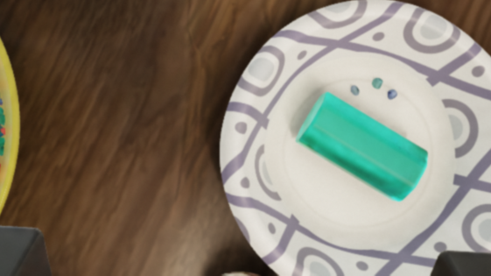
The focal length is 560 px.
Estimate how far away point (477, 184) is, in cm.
28.5
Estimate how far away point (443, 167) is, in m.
0.303
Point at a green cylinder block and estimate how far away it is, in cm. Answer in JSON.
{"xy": [371, 139], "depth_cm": 27.5}
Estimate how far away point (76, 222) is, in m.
0.293
